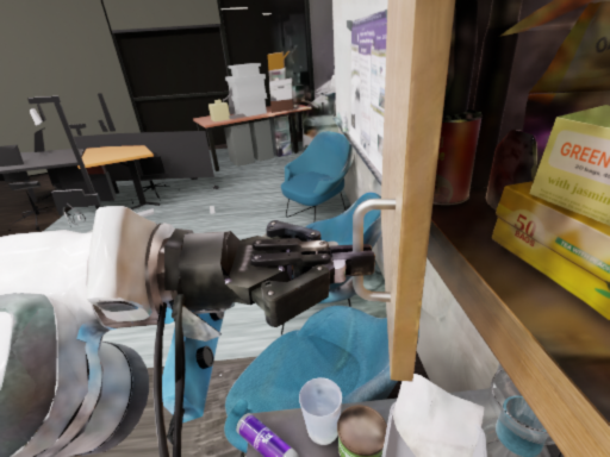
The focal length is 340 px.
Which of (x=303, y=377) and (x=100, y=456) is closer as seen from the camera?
(x=303, y=377)

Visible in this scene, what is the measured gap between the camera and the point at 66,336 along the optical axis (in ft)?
0.822

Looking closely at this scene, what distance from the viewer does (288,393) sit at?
135.7cm

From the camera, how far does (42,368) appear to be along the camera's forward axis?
0.227m

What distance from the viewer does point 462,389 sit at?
1.430 meters

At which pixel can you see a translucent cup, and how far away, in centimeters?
(316, 396), 78.0 centimeters

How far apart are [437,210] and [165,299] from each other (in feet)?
1.164

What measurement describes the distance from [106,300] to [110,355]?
126mm

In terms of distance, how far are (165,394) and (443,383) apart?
1.681 metres

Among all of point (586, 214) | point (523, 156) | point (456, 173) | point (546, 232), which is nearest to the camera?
point (586, 214)

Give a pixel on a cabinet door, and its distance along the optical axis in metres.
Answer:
(402, 207), 0.224 metres

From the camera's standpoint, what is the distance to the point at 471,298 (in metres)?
0.353

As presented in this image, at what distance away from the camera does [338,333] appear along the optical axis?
1562mm

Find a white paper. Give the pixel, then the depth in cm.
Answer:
(448, 421), 67.9 cm

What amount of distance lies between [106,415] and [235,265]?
0.542ft

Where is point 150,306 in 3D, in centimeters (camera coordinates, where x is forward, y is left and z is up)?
(26.5, 11.9, -6.0)

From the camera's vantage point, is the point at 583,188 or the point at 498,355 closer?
the point at 583,188

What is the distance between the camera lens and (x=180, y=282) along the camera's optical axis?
274mm

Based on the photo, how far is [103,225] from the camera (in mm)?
224

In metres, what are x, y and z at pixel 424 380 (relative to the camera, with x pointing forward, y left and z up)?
(0.708, -0.247, -0.314)
